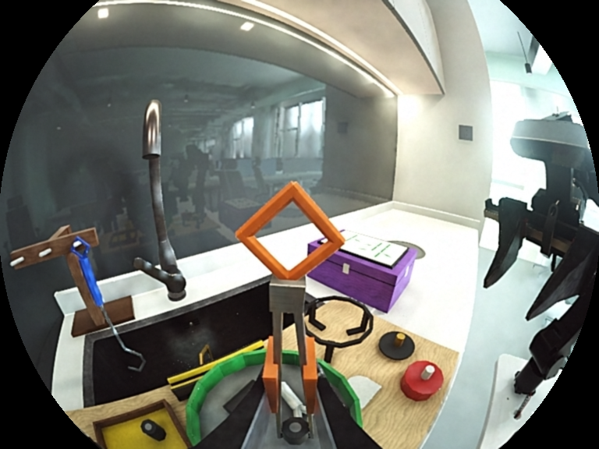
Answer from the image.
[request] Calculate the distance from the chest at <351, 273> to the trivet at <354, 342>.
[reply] Around 18.8 cm.
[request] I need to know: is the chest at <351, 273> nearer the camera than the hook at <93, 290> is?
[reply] No
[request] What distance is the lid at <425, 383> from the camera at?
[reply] Around 17.6 cm.
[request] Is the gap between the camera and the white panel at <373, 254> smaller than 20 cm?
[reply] No
